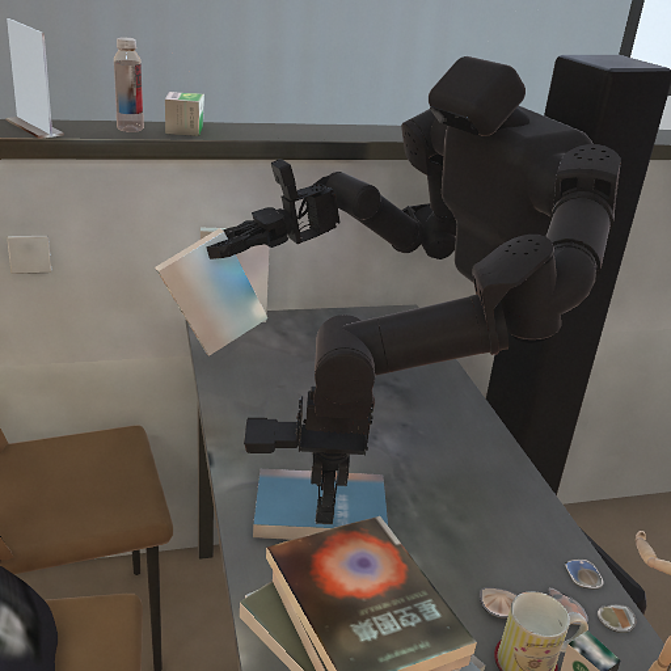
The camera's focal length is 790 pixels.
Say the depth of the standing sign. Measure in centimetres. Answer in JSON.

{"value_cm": 170}

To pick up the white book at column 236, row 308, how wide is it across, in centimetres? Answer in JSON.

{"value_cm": 15}

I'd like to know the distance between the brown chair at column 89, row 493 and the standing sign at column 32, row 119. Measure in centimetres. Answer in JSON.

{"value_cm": 82}

